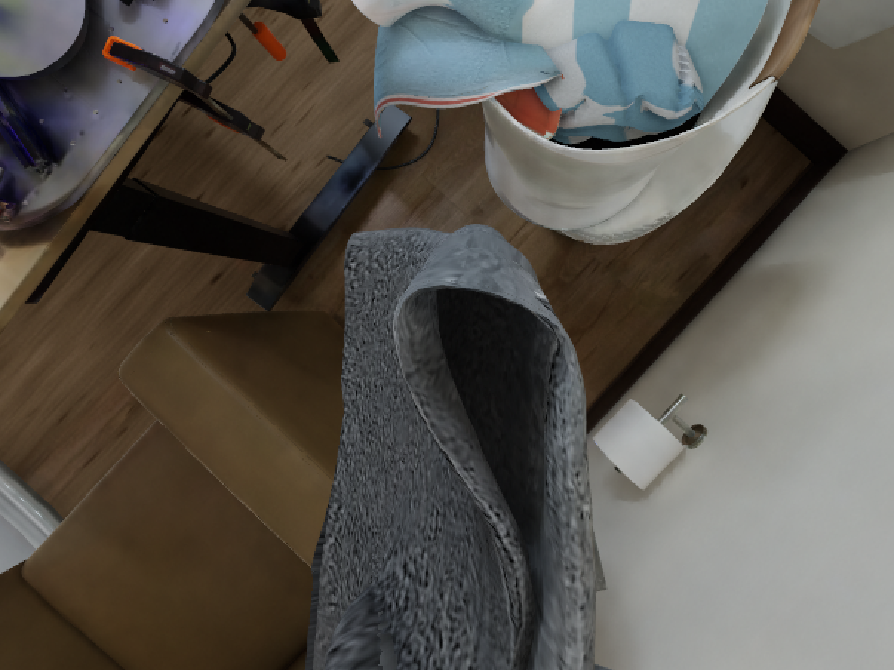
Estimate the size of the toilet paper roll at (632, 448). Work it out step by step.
Physical size ≈ 10.2 cm
Opposite edges: (616, 465), (658, 422)
Size in the image = √((658 - 616)² + (465 - 422)²) = 60 px
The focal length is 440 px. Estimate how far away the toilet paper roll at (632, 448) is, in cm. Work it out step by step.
Depth = focal length · physical size / size in the image = 440 · 10.2 / 60 = 74.8 cm
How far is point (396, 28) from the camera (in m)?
0.493
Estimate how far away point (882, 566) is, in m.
0.411
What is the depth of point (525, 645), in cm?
6.5
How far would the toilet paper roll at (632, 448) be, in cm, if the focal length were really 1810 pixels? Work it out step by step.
Depth = focal length · physical size / size in the image = 1810 · 10.2 / 60 = 307.7 cm
